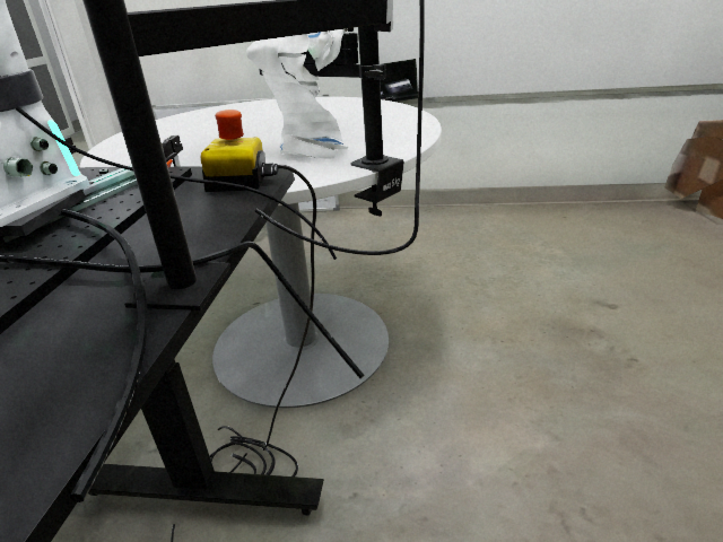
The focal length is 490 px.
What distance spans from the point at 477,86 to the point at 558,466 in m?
1.707

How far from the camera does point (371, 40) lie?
88.3 cm

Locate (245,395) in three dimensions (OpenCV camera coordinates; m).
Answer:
(-0.340, 0.367, 1.436)

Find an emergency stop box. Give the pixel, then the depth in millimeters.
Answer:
(231, 150), 681 millimeters

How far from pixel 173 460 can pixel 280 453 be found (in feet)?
0.960

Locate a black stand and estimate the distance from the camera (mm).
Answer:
[389, 176], 989 mm

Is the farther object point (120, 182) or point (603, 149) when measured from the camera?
point (603, 149)

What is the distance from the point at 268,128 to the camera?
1324 millimetres

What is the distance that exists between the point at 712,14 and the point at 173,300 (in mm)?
2514

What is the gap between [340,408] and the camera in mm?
1389

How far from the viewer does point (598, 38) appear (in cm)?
211.1

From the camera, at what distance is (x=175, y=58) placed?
232.6 centimetres

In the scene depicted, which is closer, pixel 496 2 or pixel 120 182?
pixel 120 182

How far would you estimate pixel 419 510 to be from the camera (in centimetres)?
110.4

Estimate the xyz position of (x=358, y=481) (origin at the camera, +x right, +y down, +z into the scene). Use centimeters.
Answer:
(-0.7, 50.9, 117.9)

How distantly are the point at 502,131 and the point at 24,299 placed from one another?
2.255 meters

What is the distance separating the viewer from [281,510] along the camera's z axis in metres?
1.126

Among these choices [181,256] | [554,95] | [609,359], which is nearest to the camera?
[181,256]

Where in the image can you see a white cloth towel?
[312,127]

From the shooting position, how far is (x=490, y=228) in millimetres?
2310
